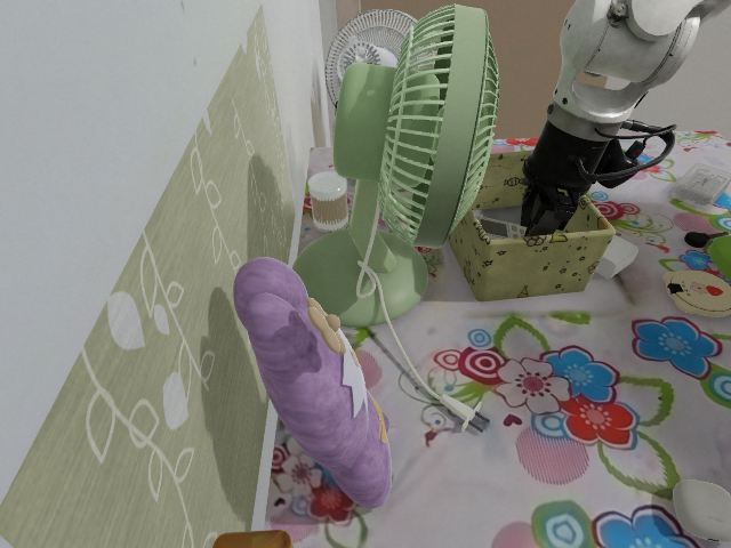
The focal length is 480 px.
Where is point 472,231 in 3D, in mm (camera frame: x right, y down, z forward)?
(129, -52, 579)

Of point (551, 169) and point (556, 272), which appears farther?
point (556, 272)

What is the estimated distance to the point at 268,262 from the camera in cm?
34.7

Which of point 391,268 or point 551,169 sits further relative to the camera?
point 391,268

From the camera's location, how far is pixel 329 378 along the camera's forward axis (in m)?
0.326

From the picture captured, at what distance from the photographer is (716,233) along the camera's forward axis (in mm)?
688

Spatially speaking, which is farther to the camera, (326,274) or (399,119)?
(326,274)

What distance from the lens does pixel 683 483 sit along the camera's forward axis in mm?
416

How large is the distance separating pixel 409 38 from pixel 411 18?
84.9 cm

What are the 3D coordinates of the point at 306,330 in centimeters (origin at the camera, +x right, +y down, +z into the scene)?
(-4.0, 3.8, 32.4)

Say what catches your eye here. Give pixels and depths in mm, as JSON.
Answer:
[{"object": "light green desk fan", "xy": [446, 162], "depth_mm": 375}, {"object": "cream cartoon compact", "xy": [706, 291], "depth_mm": 598}, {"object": "white case", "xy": [709, 506], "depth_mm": 399}, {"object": "purple plush toy", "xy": [320, 385], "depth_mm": 319}]

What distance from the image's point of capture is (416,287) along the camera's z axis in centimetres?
60.9

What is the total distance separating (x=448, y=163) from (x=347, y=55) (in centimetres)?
81.1

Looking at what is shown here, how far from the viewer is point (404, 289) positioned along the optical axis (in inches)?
23.57

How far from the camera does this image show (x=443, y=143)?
36.9 centimetres

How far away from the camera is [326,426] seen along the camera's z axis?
12.77 inches

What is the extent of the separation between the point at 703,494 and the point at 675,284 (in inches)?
11.29

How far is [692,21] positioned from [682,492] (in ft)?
1.357
